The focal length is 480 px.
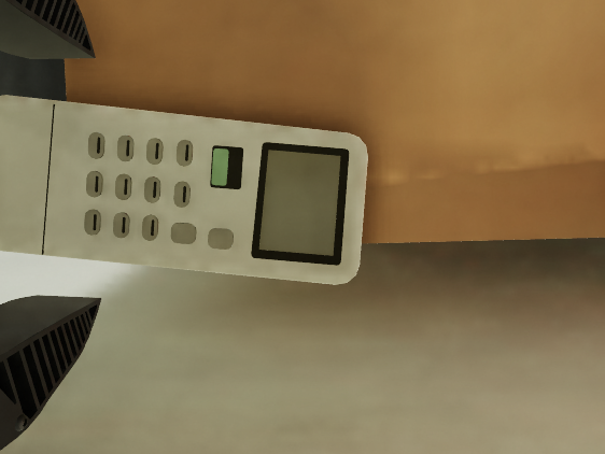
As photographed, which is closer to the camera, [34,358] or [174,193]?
[34,358]

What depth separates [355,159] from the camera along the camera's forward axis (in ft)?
0.560

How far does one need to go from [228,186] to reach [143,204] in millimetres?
31

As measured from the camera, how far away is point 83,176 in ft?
0.562

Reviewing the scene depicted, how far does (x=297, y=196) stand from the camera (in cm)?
17.2

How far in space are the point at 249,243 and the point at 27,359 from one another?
2.97 inches

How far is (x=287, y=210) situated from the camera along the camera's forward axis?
173 millimetres

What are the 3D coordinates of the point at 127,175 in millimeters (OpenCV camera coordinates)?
(-62, -18, 170)

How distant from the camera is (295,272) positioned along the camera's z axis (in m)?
0.176

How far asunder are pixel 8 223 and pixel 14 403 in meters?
0.076

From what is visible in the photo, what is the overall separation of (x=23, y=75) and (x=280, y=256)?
0.400 m

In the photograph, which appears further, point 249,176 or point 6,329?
point 249,176

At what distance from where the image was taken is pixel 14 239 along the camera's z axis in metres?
0.174

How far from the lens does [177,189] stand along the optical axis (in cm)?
17.1

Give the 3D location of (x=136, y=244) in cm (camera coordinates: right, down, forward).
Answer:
(-6.0, 0.6, 17.5)

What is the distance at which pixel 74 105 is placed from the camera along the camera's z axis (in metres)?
0.168

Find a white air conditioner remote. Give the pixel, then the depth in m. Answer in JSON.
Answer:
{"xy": [230, 182], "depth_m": 0.171}

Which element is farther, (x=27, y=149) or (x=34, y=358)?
(x=27, y=149)
